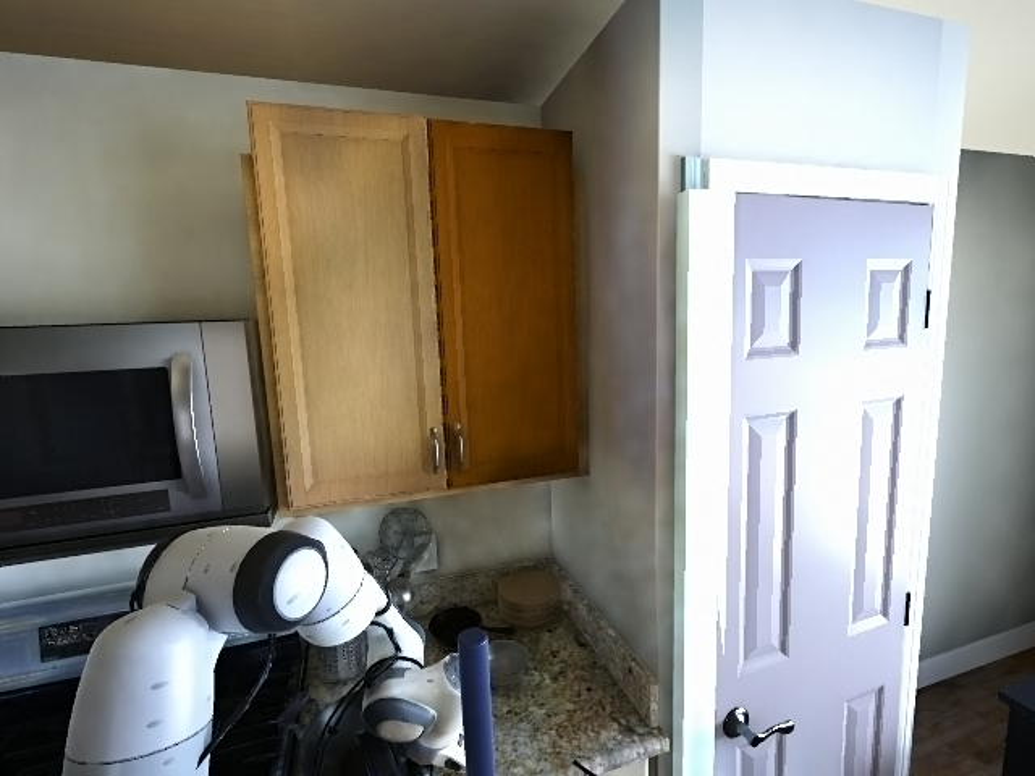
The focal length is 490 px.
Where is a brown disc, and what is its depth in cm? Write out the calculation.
Pixel: (544, 586)
Edges: (496, 589), (561, 589)
Apparent span = 561 - 496 = 65 px
Actual span ~ 19.6 cm
Depth = focal length * actual span / apparent span = 490 * 19.6 / 65 = 147.8 cm
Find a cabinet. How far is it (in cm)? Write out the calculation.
Pixel: (375, 416)
Edges: (335, 108), (375, 497)
Apparent span = sqrt((375 - 335)**2 + (497 - 108)**2) = 391 px
Actual span ~ 84.0 cm
Depth = focal length * actual span / apparent span = 490 * 84.0 / 391 = 105.3 cm
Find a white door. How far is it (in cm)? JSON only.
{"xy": [801, 584], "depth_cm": 111.6}
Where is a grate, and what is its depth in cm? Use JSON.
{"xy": [60, 746], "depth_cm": 105.6}
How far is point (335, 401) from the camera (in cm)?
109.0
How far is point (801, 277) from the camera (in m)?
1.015
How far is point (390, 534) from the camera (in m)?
1.489
